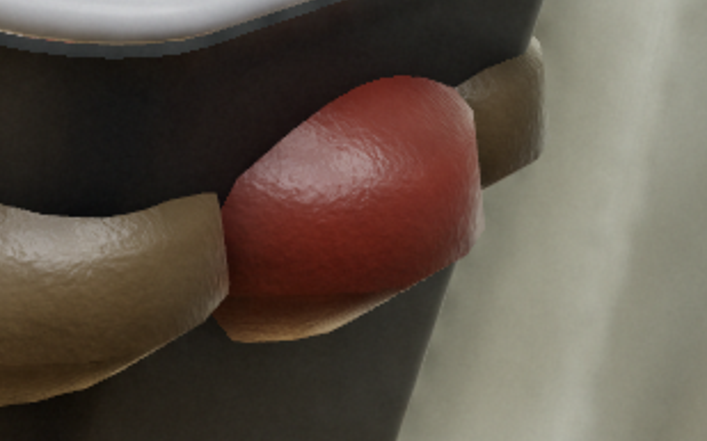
Range to the surface at x=371, y=366? Answer: 1100 mm
Could you estimate how far the surface at x=557, y=215 is from the camera? Answer: 1181 mm
the depth at the surface at x=582, y=129? Answer: 1163 mm
Tell me the distance from the viewpoint to the surface at x=698, y=238. Answer: 1254 mm
Of the two, the surface at x=175, y=275 and the surface at x=692, y=277, which is closest to the camera? Answer: the surface at x=175, y=275
How far apart are the surface at x=698, y=238 and the surface at x=602, y=321 in real space, point to point? Answer: 91 mm
Could you work out the distance between the surface at x=582, y=129 and the surface at x=371, y=366? Answer: 152 mm
